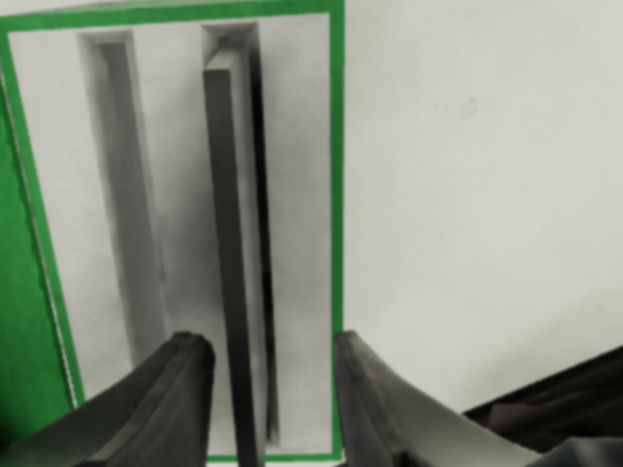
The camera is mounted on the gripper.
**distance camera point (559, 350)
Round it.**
The z-distance from the camera to point (559, 350) is 29 centimetres.

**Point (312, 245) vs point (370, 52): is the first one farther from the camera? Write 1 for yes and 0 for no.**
0

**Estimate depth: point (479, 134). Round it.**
The depth at point (479, 134) is 25 centimetres.

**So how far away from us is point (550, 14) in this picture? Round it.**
The camera sees point (550, 14) at a depth of 23 centimetres.

